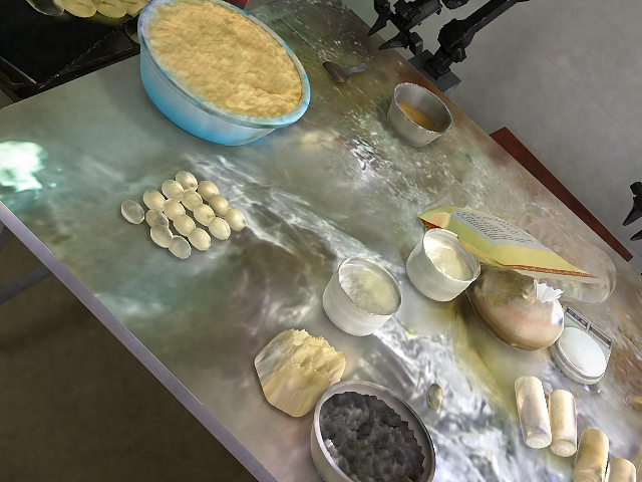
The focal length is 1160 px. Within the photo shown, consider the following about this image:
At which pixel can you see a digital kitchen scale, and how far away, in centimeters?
[587,360], 276.8 centimeters

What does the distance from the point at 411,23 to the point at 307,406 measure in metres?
1.24

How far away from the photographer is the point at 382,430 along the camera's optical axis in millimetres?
2253

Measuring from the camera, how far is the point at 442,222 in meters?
2.81

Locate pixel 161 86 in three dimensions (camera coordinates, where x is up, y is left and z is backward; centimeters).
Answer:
(34.0, 35.3, -255.9)

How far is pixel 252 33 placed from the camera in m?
2.79

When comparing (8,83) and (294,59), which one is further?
(294,59)

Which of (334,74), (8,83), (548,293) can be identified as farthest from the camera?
(334,74)

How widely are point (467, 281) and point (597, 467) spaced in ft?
1.62

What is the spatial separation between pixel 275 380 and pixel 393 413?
25.1 cm

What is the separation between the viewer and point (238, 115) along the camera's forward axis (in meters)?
2.55

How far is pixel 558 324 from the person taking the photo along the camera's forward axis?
2674 millimetres

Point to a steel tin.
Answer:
(370,296)

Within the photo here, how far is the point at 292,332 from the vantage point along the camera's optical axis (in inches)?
92.06

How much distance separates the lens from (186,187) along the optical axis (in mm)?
2487

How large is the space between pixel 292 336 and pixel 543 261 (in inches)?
26.65

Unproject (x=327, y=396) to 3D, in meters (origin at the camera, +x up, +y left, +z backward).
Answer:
(-0.297, -0.012, -2.222)

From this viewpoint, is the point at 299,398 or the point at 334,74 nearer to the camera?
the point at 299,398

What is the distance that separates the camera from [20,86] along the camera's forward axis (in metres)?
2.50
